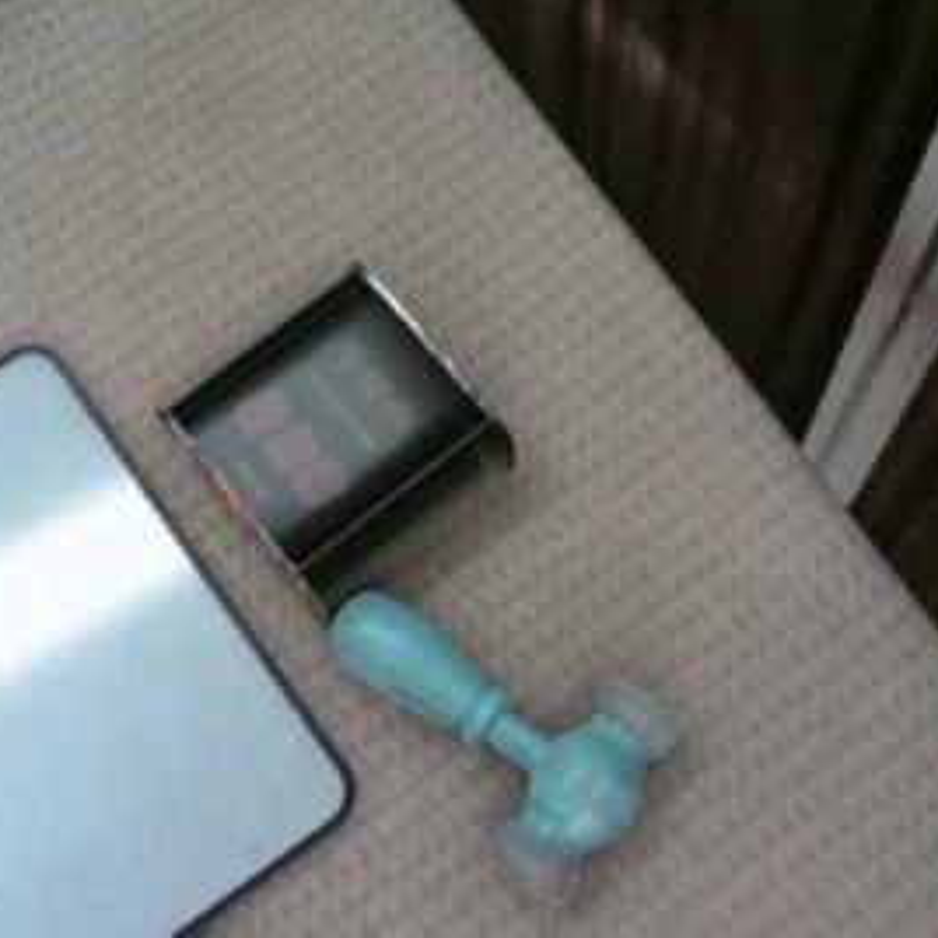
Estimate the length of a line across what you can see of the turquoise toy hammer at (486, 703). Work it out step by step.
Physical size ≈ 12.2 cm
Edges: (360, 594), (627, 825)
Apparent size = sqrt((627 - 360)^2 + (825 - 594)^2) = 353 px
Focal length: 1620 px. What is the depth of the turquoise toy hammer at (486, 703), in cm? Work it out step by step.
Distance = focal length * physical size / apparent size = 1620 * 12.2 / 353 = 56.0 cm
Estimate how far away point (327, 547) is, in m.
0.56
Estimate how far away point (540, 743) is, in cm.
55.6
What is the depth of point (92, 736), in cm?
58.2
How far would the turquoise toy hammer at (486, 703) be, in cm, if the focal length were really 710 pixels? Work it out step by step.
Distance = focal length * physical size / apparent size = 710 * 12.2 / 353 = 24.5 cm
